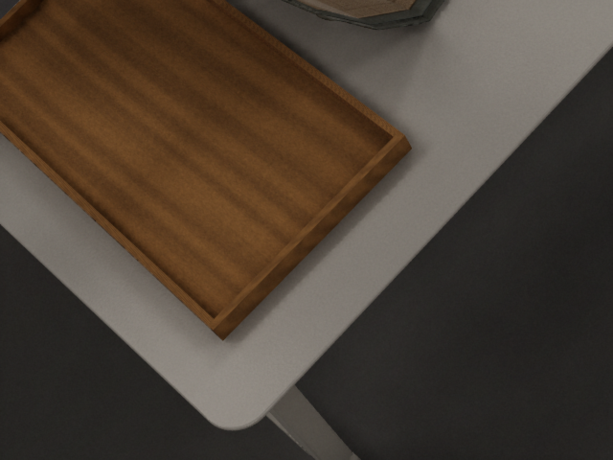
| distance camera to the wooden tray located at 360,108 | 1.63 m |
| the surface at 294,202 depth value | 1.62 m |
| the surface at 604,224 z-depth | 2.41 m |
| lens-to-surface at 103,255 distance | 1.68 m |
